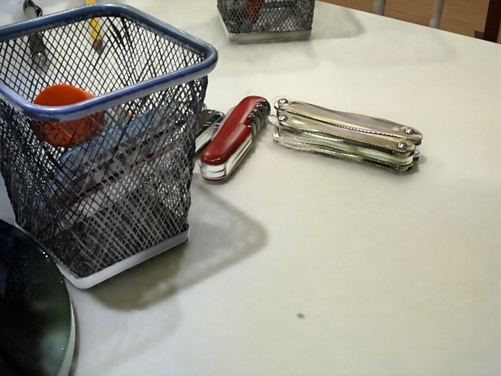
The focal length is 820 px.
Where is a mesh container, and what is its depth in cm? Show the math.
Pixel: (145, 224)
Opposite edges: (109, 2), (109, 277)
Size in pixels = 277 − 2 = 275 px
Actual size ≈ 14.2 cm
Distance from the camera = focal length × actual size ÷ size in pixels = 820 × 14.2 ÷ 275 = 42.3 cm
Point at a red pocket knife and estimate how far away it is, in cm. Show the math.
Pixel: (224, 160)
Opposite edges: (215, 126), (250, 147)
Size in pixels = √((250 − 215)² + (147 − 126)²) = 41 px
Actual size ≈ 2.5 cm
Distance from the camera = focal length × actual size ÷ size in pixels = 820 × 2.5 ÷ 41 = 50.0 cm
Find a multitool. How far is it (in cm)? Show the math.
Pixel: (342, 128)
Opposite edges: (266, 116), (420, 152)
Size in pixels = √((420 − 266)² + (152 − 116)²) = 158 px
Actual size ≈ 9.9 cm
Distance from the camera = focal length × actual size ÷ size in pixels = 820 × 9.9 ÷ 158 = 51.4 cm
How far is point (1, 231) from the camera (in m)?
0.417
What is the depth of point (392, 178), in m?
0.493
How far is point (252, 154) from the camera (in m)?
0.514
